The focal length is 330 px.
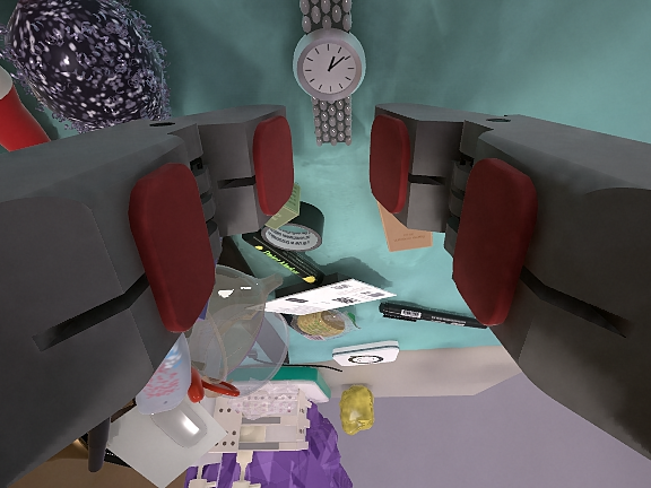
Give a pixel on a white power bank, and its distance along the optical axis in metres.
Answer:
[381, 351], 0.465 metres

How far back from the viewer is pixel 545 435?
58.50 inches

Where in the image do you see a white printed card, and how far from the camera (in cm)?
[331, 288], 25.5 cm

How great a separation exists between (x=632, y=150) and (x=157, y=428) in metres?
0.295

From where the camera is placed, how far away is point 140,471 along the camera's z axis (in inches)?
9.55

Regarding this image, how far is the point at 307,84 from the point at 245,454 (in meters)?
0.672

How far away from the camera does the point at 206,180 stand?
0.297 feet

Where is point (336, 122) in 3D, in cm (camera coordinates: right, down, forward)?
(0.5, -5.3, 14.6)

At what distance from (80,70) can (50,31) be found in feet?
0.035

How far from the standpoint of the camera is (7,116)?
0.135m

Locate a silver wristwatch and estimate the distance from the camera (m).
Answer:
[326,28], 0.112 m

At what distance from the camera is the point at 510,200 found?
0.176 feet

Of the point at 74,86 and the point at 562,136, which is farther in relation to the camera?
the point at 74,86

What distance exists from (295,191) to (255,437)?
0.587 m

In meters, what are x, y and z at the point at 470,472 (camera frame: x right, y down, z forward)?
(0.644, 1.009, 1.446)

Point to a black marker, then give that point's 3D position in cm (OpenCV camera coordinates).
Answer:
(399, 308), at (7.5, 6.5, 33.3)

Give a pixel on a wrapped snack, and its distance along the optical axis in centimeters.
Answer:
(304, 325), 34.2 centimeters

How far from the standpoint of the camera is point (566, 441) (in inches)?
57.72

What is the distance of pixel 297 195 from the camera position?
185mm

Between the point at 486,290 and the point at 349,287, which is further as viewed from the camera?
the point at 349,287

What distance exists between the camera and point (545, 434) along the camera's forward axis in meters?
1.488

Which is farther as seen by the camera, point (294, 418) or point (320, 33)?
point (294, 418)
